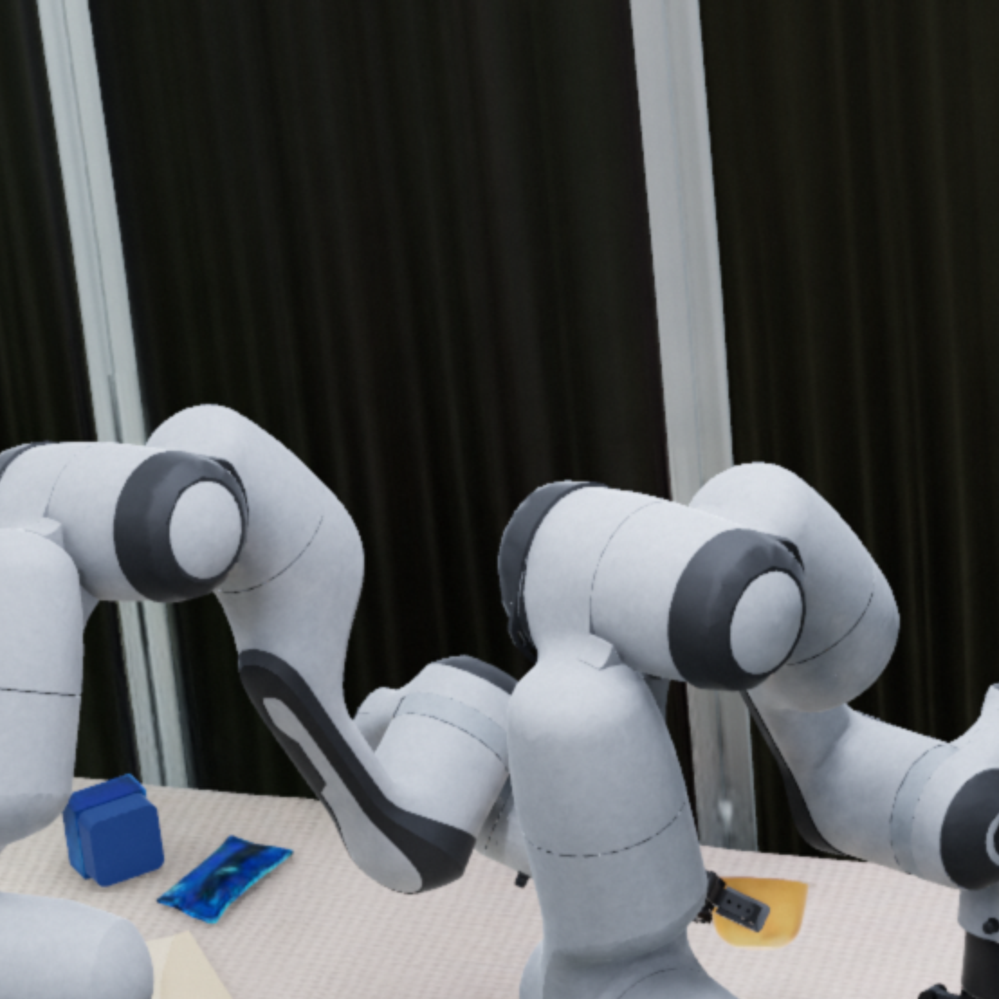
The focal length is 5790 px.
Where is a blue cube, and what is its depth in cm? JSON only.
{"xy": [114, 843], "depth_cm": 472.8}
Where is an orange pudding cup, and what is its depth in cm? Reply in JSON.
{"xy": [788, 916], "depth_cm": 438.5}
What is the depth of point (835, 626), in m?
3.786
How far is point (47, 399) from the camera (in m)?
5.107
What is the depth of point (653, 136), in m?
4.938
